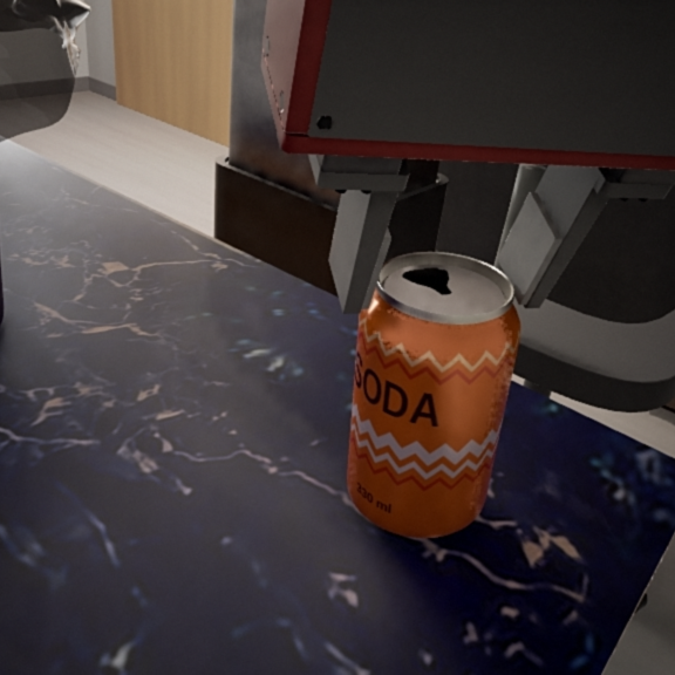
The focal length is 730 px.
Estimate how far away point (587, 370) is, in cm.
103.0
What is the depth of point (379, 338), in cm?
27.7
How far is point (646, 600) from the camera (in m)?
1.260
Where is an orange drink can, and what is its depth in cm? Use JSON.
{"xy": [418, 438], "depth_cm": 28.8}
